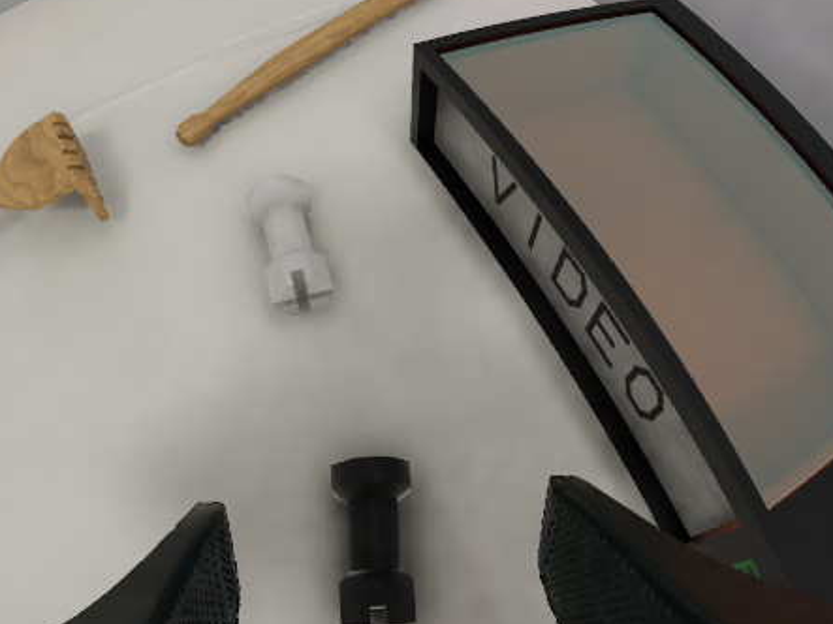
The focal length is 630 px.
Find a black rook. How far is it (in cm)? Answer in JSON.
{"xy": [378, 504], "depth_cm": 16.7}
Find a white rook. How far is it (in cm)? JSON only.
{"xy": [286, 243], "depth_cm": 20.0}
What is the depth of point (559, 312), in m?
0.200
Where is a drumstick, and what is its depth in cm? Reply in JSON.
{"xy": [241, 94], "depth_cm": 24.0}
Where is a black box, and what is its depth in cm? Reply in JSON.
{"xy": [704, 373], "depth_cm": 14.5}
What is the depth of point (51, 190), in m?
0.194
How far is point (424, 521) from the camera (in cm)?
18.3
